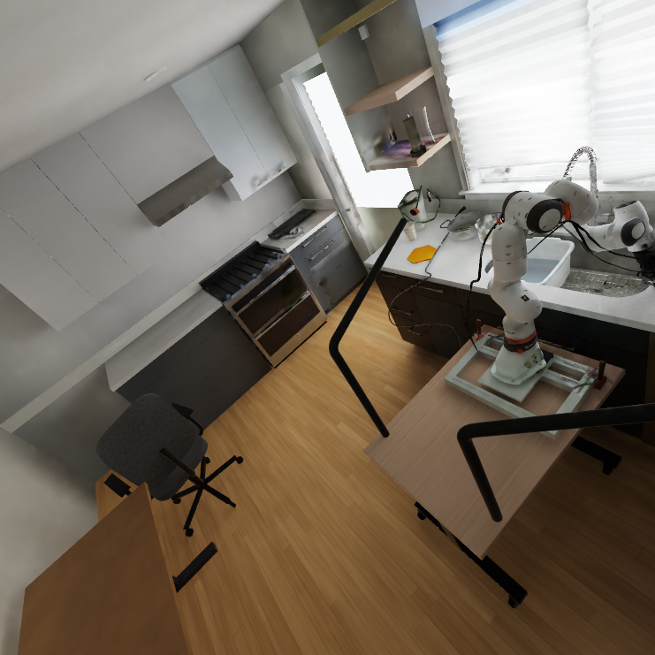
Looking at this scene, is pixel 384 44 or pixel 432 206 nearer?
pixel 384 44

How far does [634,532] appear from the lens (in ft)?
5.231

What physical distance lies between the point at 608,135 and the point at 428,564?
2.171 m

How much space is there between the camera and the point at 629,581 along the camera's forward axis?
4.897 ft

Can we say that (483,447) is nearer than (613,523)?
Yes

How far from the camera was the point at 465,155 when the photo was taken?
2.176 m

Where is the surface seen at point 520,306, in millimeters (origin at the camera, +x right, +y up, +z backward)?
(683, 74, -1279)

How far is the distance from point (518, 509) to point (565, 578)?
72.9cm

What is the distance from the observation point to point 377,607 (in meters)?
1.830

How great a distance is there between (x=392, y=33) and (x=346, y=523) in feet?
9.230

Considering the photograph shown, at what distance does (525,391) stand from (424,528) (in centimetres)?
103.5

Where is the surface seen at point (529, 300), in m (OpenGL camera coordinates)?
(0.712, 0.095, -1.268)

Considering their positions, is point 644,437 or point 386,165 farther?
point 386,165

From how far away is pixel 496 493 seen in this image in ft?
4.212

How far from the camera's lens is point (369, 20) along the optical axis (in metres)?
2.041

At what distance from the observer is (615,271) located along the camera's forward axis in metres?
1.781

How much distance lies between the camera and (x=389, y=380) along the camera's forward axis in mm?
2908
